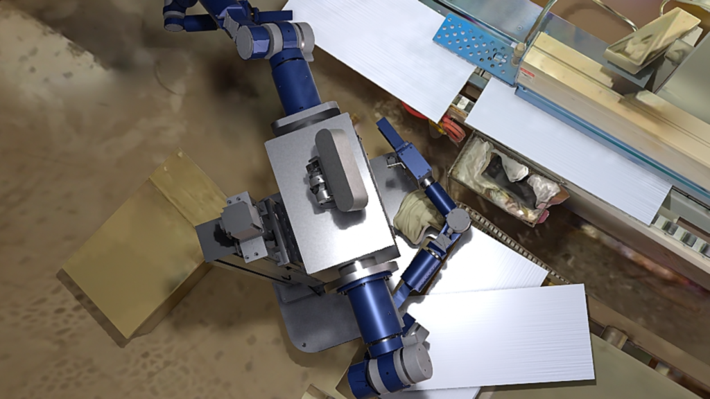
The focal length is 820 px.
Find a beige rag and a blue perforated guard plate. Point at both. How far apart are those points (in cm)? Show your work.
Beige rag: at (412, 212), depth ≈ 230.0 cm
Blue perforated guard plate: at (456, 21), depth ≈ 200.6 cm
Gap across the image ≈ 48.2 cm
Depth gap = 230.0 − 200.6 = 29.4 cm
Distance = √(gap across the image² + depth gap²) = √(48.2² + 29.4²) = 56.5 cm
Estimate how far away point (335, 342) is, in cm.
252.0
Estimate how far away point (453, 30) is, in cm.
200.2
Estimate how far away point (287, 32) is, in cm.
172.0
